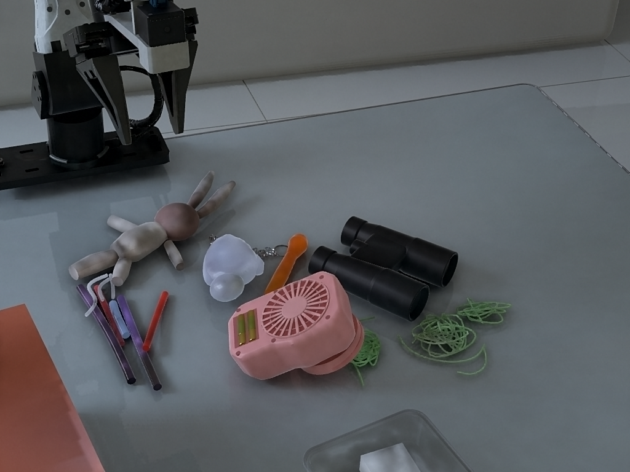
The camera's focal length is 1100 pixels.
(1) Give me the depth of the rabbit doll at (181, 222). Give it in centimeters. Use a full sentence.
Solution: The range from the camera to the rabbit doll at (181, 222) is 114.6 cm.
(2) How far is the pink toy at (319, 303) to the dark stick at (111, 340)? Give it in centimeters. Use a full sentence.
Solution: The distance of the pink toy at (319, 303) from the dark stick at (111, 340) is about 20.6 cm.
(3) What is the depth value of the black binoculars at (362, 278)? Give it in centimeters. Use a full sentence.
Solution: The distance between the lens and the black binoculars at (362, 278) is 108.7 cm.
